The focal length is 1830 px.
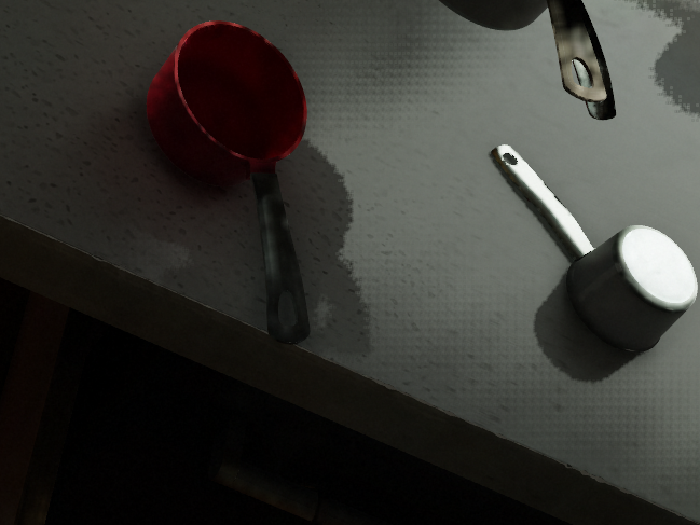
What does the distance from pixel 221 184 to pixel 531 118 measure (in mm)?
211

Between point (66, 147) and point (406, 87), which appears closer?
point (66, 147)

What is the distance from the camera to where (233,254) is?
76.4 cm

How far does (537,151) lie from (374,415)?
0.637 ft

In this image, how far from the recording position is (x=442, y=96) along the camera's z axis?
0.898m

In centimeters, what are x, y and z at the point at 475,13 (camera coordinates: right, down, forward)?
(5.4, -10.7, 79.0)

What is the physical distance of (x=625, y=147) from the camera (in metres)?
0.951

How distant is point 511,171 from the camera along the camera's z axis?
88.7 centimetres

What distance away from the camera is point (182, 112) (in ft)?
2.454

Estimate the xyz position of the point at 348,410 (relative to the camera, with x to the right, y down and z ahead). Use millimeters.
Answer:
(-1, 63, 782)

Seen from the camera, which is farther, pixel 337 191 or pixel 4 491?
pixel 337 191

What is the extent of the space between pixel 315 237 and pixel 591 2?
29.4 centimetres

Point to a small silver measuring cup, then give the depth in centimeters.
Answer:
(628, 289), 83.5 centimeters

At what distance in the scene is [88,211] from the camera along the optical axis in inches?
29.00

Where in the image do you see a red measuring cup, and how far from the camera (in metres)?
(223,120), 0.797 metres

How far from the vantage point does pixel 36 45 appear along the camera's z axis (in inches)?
30.51

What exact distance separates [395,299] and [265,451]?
9.7cm

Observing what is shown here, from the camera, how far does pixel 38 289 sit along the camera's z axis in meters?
0.743
